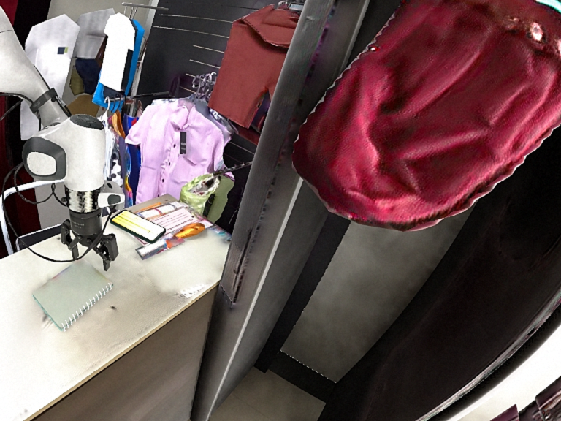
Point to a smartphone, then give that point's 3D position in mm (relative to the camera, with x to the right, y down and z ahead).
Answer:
(125, 220), at (-464, 30, 740)

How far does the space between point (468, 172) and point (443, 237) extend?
1012 millimetres

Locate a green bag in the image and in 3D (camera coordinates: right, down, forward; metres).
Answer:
(212, 200), at (-0.223, -0.033, 0.897)

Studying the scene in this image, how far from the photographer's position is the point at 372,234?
1351 millimetres

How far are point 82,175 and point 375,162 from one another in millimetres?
506

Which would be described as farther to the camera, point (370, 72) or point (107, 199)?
point (107, 199)

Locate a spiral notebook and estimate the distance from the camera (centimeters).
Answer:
(65,306), 44.1 centimeters

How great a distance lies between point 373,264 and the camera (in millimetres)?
1392

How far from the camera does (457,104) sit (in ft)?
1.085

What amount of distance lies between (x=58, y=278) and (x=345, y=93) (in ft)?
2.359

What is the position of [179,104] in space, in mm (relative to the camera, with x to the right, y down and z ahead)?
(-413, -434, 1023)

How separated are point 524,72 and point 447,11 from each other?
0.535 ft

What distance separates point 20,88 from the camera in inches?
13.36

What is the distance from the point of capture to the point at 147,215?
0.816m

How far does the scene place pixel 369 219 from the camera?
0.424m

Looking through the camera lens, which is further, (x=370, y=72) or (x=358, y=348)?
(x=358, y=348)

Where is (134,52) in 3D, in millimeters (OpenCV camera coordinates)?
(-722, -784, 1086)

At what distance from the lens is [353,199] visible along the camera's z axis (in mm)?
425

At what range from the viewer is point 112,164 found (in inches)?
43.92

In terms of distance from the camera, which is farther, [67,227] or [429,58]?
[67,227]
